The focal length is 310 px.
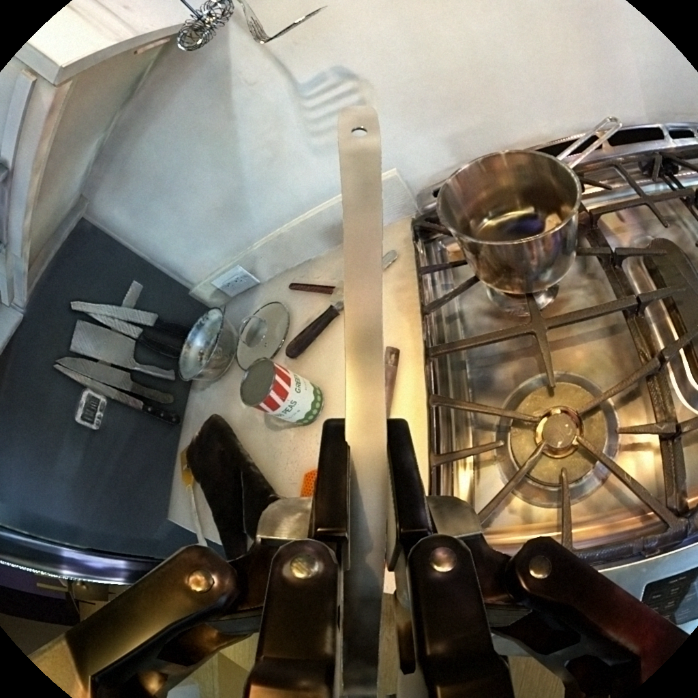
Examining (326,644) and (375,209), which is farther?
(375,209)

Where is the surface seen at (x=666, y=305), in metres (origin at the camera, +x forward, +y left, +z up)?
(0.243, -0.415, 0.057)

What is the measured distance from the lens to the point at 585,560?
0.566 feet

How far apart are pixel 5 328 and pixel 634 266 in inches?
43.11

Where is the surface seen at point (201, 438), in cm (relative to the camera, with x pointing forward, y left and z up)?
(58.3, 31.4, -19.1)

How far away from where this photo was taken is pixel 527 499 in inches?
11.30

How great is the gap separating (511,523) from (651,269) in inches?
15.30

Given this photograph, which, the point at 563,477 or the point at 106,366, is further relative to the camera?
the point at 106,366

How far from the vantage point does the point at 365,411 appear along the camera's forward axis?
3.04 inches

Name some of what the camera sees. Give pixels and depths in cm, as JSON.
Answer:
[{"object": "steel saucepan", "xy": [514, 195], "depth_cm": 34.7}, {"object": "cleaver", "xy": [84, 341], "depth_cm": 52.4}, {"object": "black oven mitt", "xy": [249, 496], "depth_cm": 42.5}]

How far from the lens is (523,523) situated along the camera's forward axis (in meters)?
0.28

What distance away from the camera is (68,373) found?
479 mm

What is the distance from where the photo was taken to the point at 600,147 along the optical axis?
30.4cm

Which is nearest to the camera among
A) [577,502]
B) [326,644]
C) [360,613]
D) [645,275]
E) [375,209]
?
[326,644]

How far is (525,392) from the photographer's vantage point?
33.9 centimetres

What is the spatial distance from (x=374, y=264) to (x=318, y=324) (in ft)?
1.49

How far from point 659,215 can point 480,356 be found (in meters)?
0.35

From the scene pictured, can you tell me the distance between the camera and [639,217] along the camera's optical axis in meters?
0.31
